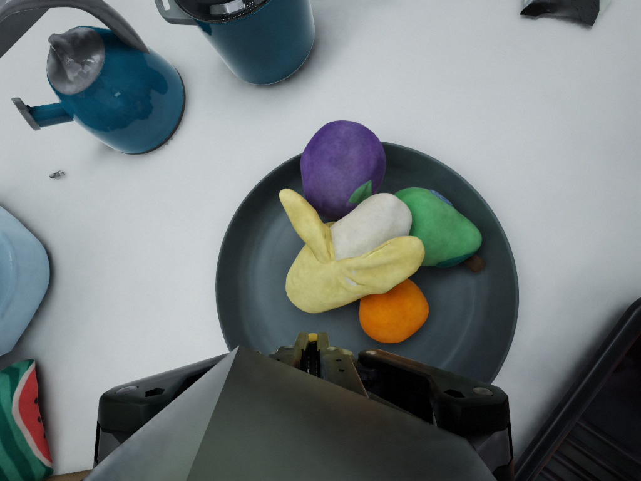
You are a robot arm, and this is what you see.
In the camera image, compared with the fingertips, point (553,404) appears lower.
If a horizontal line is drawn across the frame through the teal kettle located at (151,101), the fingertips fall below it.
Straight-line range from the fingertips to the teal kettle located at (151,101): 0.293 m.
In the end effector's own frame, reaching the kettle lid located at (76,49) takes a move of 0.217 m left, 0.250 m up and 0.037 m forward.
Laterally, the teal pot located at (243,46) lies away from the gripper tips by 0.063 m left.
